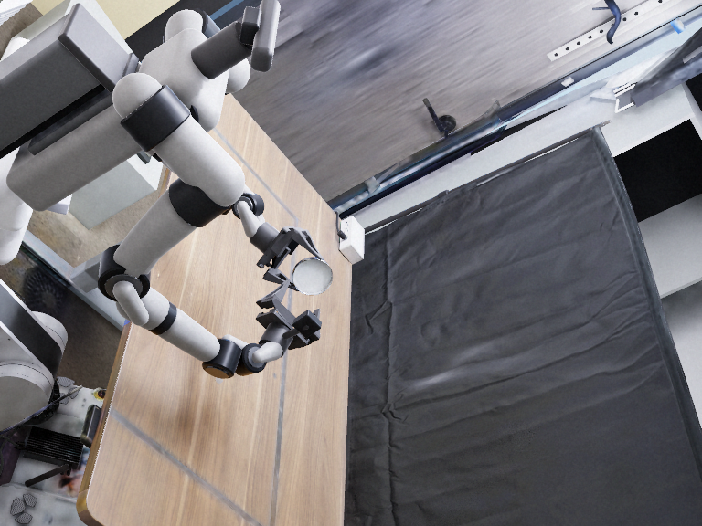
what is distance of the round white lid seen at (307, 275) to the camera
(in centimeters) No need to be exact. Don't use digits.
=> two hundred eighteen centimetres
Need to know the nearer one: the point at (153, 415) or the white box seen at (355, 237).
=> the point at (153, 415)
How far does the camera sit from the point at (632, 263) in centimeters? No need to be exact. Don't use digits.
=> two hundred sixty-two centimetres
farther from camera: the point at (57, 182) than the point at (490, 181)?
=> no
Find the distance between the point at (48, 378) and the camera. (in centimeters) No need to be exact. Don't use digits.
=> two hundred fifty-six centimetres
